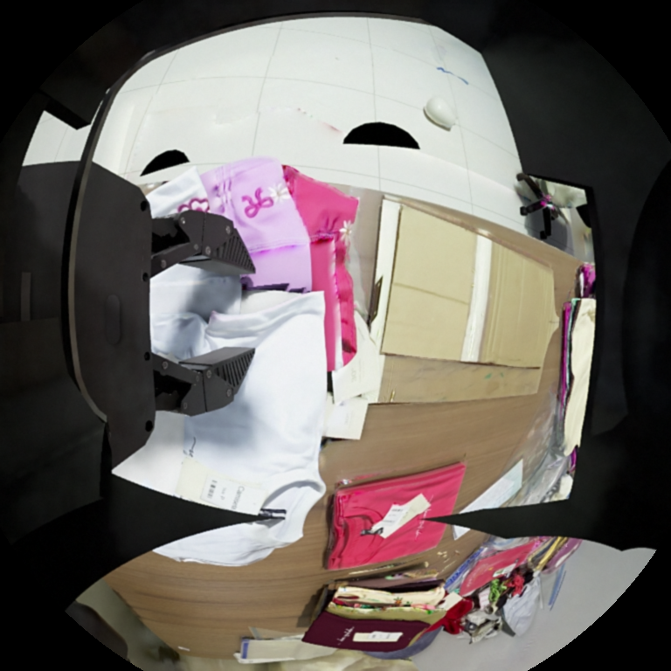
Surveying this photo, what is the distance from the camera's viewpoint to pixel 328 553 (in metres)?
0.319

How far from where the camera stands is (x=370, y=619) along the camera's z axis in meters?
0.267

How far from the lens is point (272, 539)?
231 mm

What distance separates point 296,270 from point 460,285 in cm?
23.2

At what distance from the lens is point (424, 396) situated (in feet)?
1.131

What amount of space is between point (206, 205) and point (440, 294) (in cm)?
28.7

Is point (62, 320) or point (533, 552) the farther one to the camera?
point (533, 552)

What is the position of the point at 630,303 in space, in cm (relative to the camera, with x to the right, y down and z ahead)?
(1.8, -0.2, 0.9)

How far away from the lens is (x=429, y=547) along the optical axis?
1.209ft

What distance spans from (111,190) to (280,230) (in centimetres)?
17.7

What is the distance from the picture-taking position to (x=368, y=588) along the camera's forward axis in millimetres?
335

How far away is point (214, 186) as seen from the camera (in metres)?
0.185

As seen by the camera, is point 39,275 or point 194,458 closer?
point 39,275

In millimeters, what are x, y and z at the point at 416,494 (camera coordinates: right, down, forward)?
(121, 239, 338)

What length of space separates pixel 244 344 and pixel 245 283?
0.052 m

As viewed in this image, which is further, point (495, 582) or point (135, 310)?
point (495, 582)

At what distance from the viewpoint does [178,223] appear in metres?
0.097
